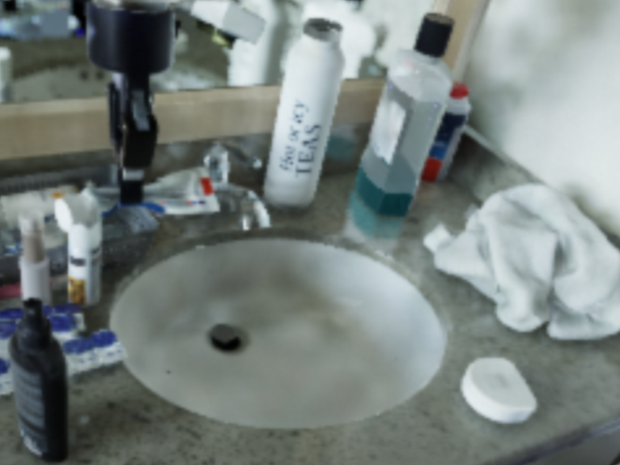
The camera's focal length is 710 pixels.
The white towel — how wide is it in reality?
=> 229mm
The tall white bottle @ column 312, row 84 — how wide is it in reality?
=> 68mm
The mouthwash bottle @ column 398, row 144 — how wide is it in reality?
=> 89mm
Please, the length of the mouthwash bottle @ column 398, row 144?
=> 220mm
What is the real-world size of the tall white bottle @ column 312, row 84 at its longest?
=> 251mm
